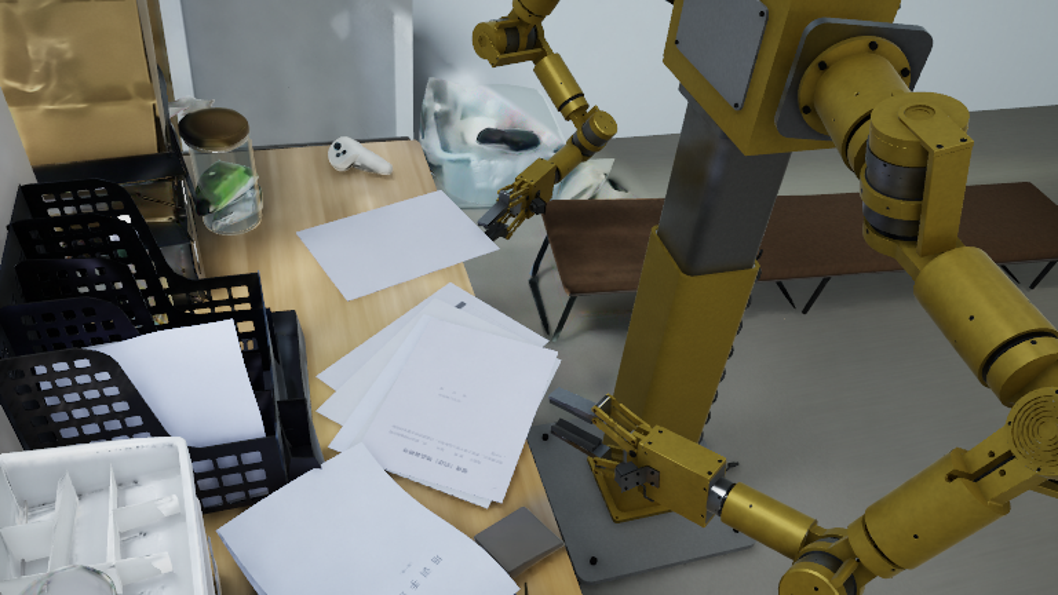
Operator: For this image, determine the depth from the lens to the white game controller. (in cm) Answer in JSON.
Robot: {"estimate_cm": 160.9}
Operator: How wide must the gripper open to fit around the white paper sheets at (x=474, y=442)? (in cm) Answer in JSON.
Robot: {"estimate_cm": 21.1}
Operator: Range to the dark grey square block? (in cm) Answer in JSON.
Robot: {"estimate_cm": 102.7}
